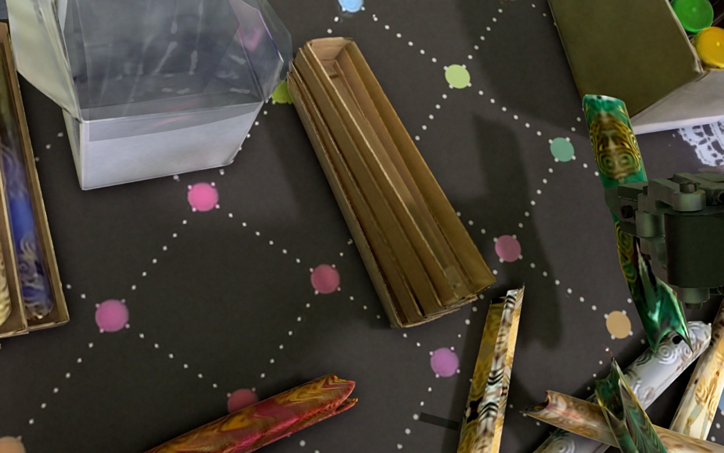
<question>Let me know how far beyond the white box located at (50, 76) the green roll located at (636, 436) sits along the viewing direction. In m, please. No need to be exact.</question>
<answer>approx. 0.06 metres</answer>
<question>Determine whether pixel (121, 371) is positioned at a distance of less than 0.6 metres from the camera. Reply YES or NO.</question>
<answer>YES</answer>
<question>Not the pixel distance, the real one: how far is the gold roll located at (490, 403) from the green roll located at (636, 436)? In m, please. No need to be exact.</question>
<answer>approx. 0.06 metres</answer>
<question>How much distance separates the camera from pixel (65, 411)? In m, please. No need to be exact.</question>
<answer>approx. 0.35 metres</answer>
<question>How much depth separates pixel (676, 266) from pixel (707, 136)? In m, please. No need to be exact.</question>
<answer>approx. 0.21 metres</answer>
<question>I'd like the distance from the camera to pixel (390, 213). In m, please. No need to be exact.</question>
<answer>approx. 0.37 metres</answer>
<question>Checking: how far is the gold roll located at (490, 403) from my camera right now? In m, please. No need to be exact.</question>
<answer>approx. 0.38 metres</answer>
